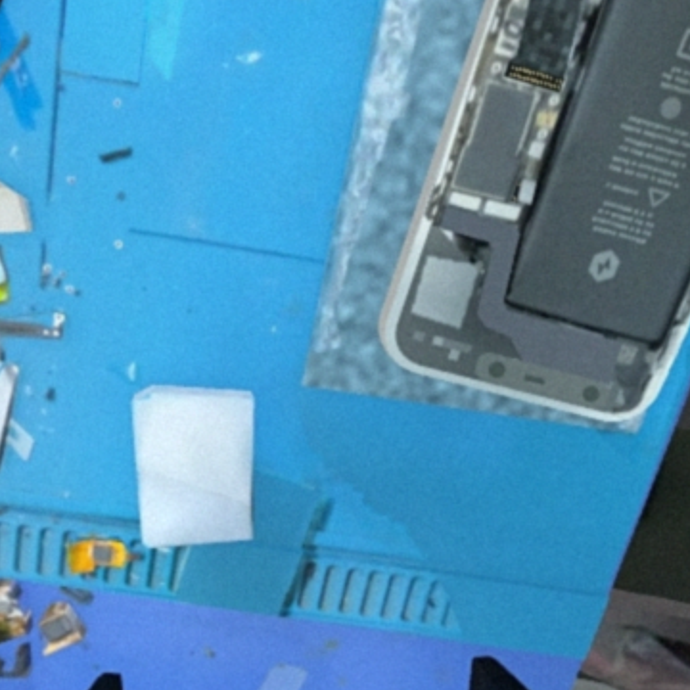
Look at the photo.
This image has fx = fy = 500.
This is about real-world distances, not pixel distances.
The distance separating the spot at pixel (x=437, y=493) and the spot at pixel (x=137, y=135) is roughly 13.0 centimetres.
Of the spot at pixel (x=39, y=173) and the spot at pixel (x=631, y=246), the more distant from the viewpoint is the spot at pixel (x=631, y=246).
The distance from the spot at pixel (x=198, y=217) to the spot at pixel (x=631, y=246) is 10.4 centimetres.
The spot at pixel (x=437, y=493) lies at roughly 16.1 centimetres from the camera.
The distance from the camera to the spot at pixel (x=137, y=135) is 11.0 centimetres.
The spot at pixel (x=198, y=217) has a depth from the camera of 12.0 centimetres.
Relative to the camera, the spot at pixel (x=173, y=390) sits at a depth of 13.2 centimetres.
